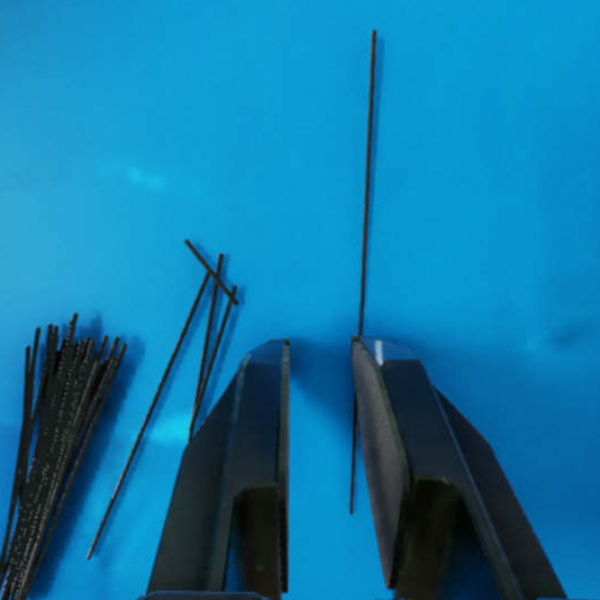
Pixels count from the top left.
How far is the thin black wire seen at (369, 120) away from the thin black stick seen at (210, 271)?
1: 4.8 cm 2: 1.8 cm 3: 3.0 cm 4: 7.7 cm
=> 1
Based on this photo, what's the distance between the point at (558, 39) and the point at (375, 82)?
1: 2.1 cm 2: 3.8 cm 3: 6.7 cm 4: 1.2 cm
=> 2
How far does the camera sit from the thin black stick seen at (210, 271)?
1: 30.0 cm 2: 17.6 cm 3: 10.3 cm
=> 3
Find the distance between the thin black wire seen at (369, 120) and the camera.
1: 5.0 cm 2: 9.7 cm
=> 2
